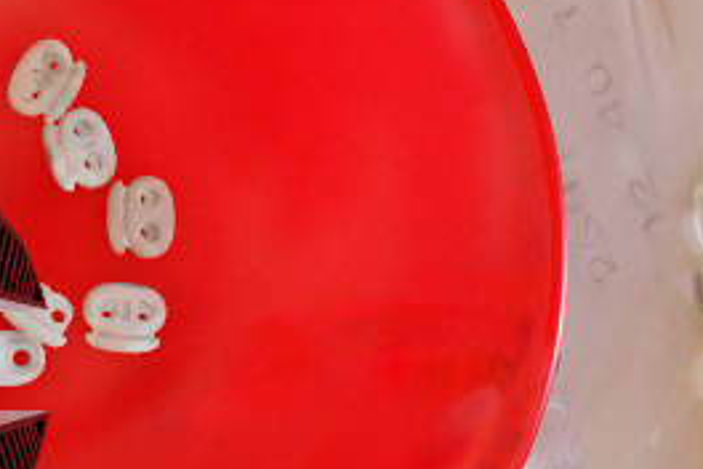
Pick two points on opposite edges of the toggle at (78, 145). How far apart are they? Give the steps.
Physical size: about 2.3 cm
Endpoints: (67, 111), (92, 189)
Apparent size = sqrt((92 - 67)^2 + (189 - 111)^2) = 82 px
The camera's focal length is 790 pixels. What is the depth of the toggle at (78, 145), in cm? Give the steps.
Distance = focal length * physical size / apparent size = 790 * 2.3 / 82 = 22.2 cm
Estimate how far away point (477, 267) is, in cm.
20.1
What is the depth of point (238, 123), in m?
0.23
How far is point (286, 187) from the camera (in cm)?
23.3
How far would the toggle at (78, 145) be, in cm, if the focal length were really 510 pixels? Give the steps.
Distance = focal length * physical size / apparent size = 510 * 2.3 / 82 = 14.3 cm
